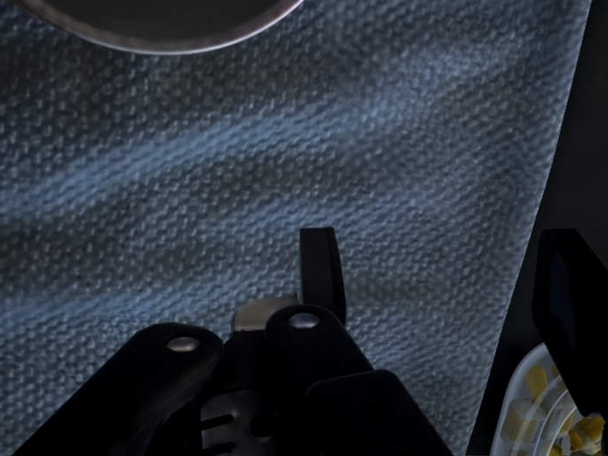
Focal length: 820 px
How far does the camera sit from pixel (548, 324)? around 16 cm
How far does the camera sit from pixel (575, 315)? around 15 cm
How far does the camera sit from pixel (548, 307)? around 16 cm
How far does the camera sit from pixel (210, 273)? around 31 cm
How far does the camera sit from pixel (179, 97)? around 27 cm
How far does the camera sit from pixel (397, 256)? around 33 cm
Tell me the distance from the viewpoint to pixel (379, 16). around 29 cm
Measure the straight-line distance from pixel (548, 324) to pixel (210, 273). around 17 cm
